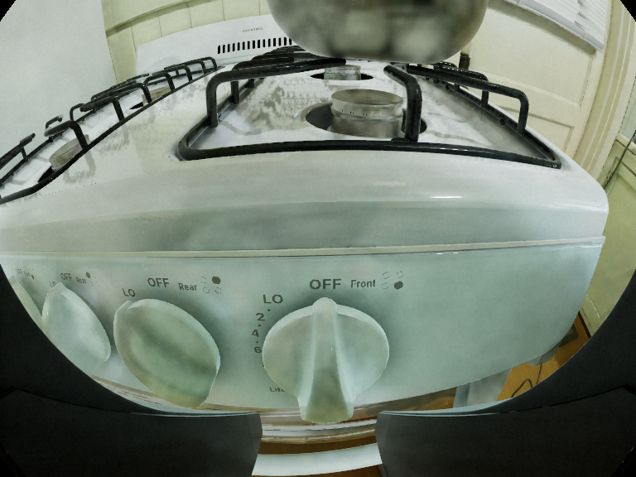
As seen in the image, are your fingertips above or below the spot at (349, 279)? Below
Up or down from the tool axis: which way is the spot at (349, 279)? Up
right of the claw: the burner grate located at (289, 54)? No
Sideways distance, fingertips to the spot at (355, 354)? Right: 1.4 cm
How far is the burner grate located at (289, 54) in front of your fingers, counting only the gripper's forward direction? 15.4 cm
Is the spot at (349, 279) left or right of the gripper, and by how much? Right: 1.2 cm
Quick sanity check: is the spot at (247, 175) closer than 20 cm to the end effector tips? Yes
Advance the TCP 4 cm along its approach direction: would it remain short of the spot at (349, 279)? No
